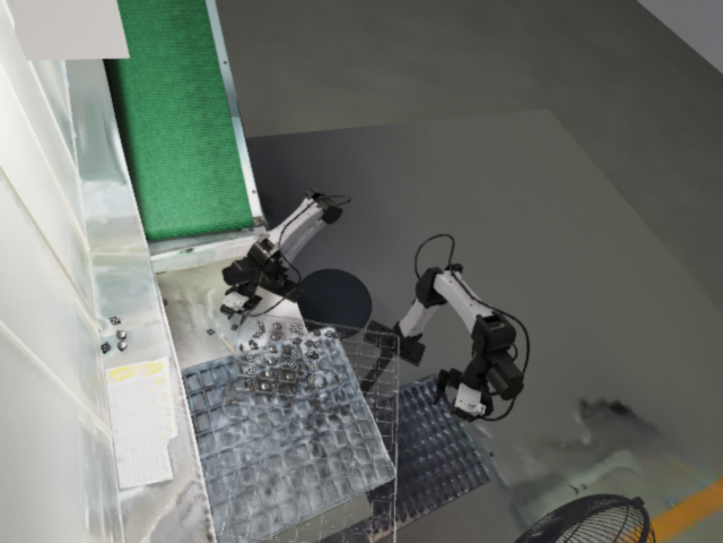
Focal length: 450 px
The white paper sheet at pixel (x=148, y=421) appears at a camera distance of 882 millimeters.
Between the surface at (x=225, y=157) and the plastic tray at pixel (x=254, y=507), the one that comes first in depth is the plastic tray at pixel (x=254, y=507).
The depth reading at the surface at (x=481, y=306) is 1030 millimeters.
